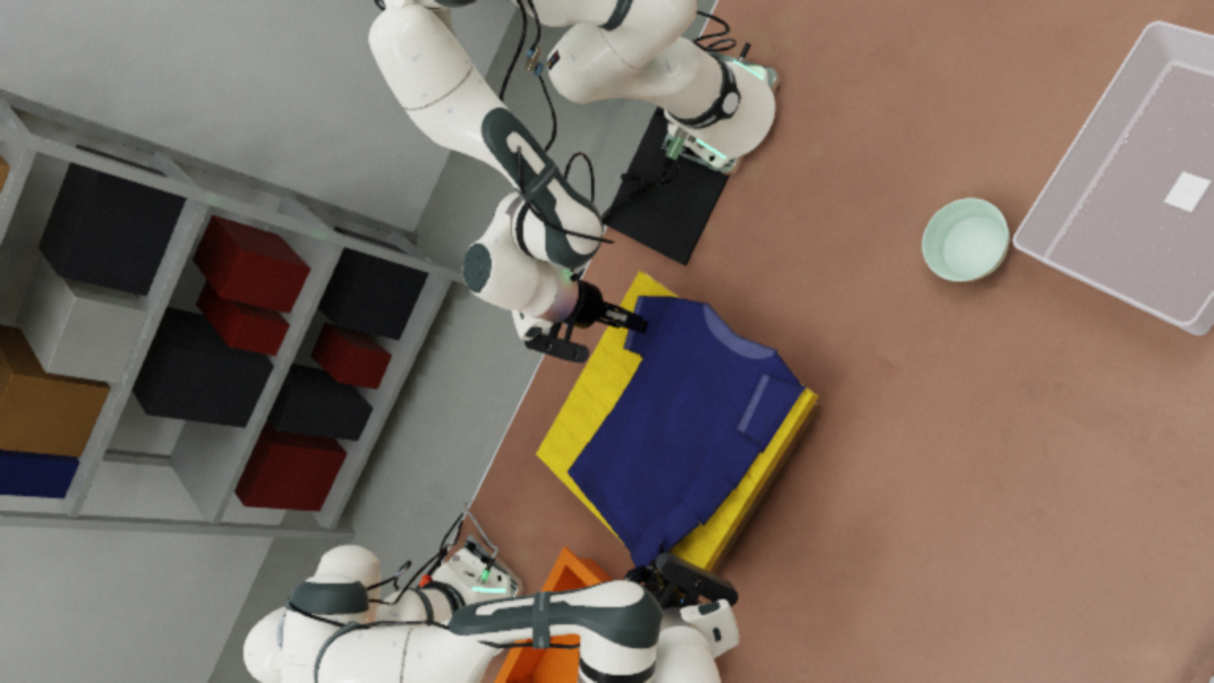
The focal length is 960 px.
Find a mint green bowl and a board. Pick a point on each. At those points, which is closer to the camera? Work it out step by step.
Mint green bowl: at (953, 244), depth ≈ 141.0 cm
Board: at (557, 451), depth ≈ 173.7 cm
Comparison: 141.0 < 173.7
Answer: mint green bowl
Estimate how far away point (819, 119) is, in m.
1.60
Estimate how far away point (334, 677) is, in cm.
115.9
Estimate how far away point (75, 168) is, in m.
2.51
